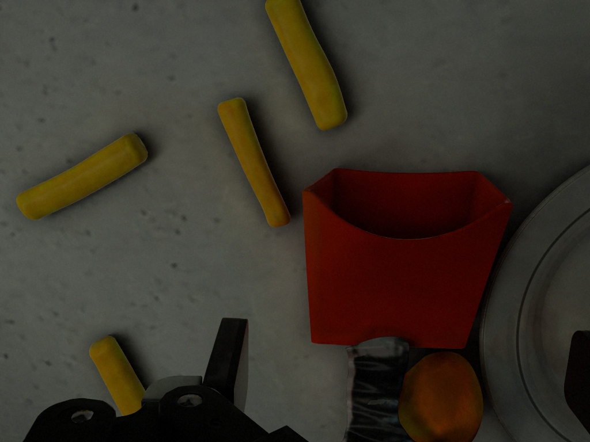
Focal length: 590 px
From the lens, the surface at column 578, row 46 is about 0.223 meters away.
The distance from the camera to the red fry box at pixel column 434, row 247 is 0.206 meters.
The distance between the lens and the surface at column 482, row 313 is 0.232 meters.
The yellow fry at pixel column 47, row 196 is at a depth of 0.228 meters.
The estimated depth of the surface at column 471, row 168 from the camera is 0.235 meters.
By my estimate, the surface at column 472, row 23 is 0.221 meters from the camera.
